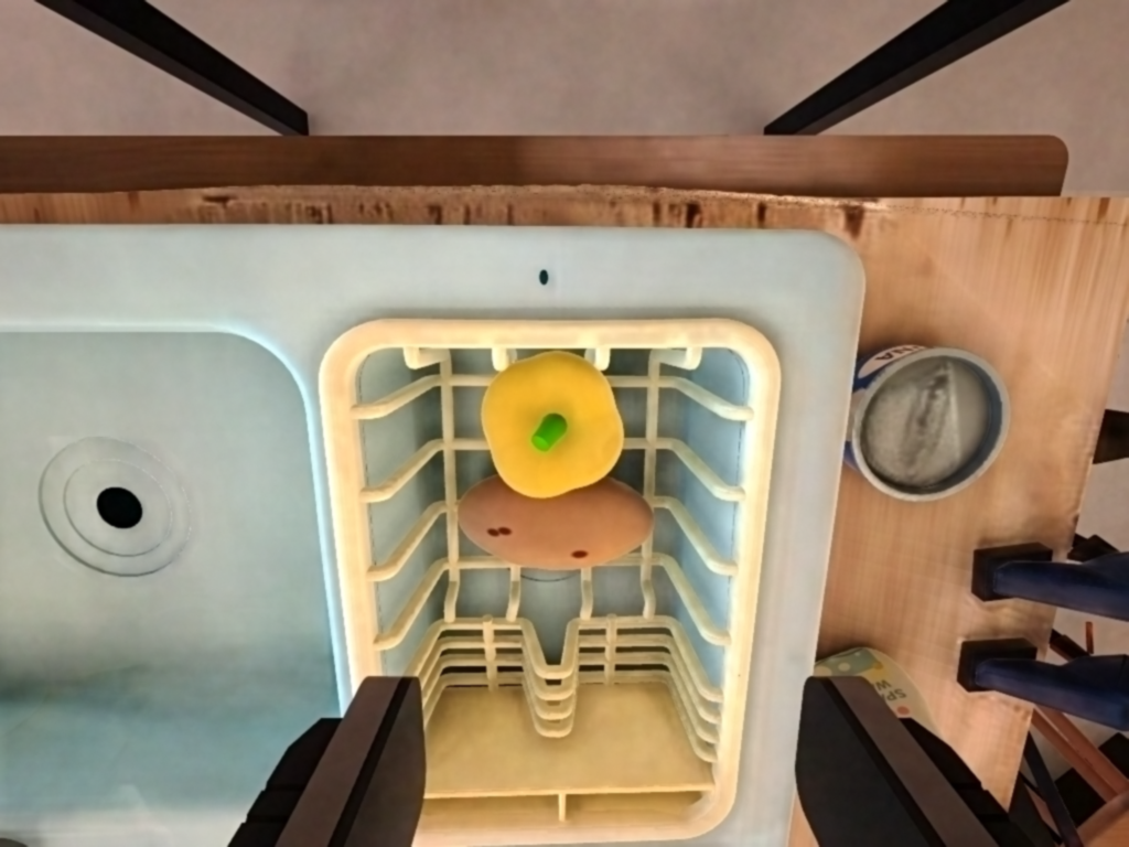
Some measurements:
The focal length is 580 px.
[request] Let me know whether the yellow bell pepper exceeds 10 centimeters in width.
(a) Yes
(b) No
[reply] b
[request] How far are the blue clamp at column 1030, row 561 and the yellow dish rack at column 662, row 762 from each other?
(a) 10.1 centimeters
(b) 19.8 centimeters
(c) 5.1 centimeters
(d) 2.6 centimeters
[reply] b
